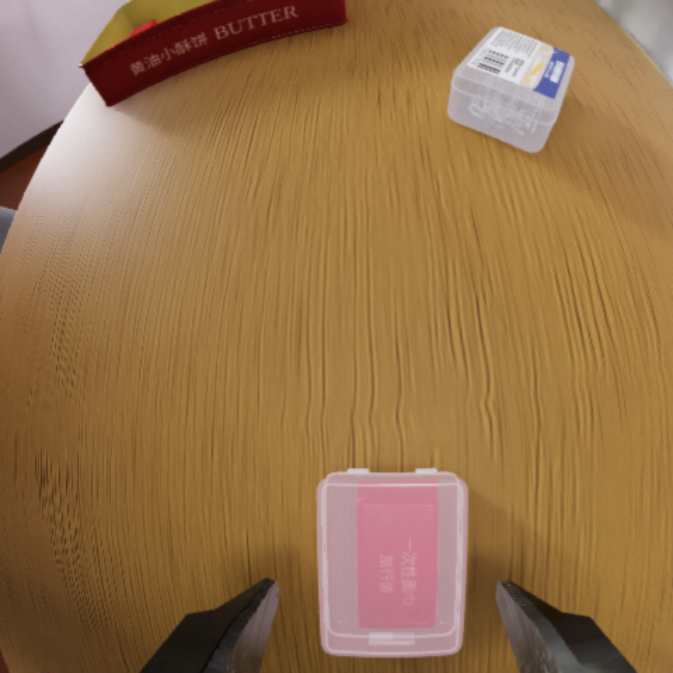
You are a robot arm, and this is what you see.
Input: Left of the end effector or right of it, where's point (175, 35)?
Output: Left
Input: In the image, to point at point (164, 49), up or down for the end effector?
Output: Up
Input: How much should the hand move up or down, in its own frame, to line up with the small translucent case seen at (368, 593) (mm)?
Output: Down: 7 millimetres
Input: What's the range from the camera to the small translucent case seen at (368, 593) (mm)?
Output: 98 millimetres
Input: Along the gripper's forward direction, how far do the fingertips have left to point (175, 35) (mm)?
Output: 62 millimetres
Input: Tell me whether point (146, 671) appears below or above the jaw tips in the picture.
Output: Below
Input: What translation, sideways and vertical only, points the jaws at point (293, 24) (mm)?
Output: Left: 78 millimetres; up: 345 millimetres
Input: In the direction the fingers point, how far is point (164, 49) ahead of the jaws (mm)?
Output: 69 millimetres
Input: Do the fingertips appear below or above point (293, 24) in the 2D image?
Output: Below
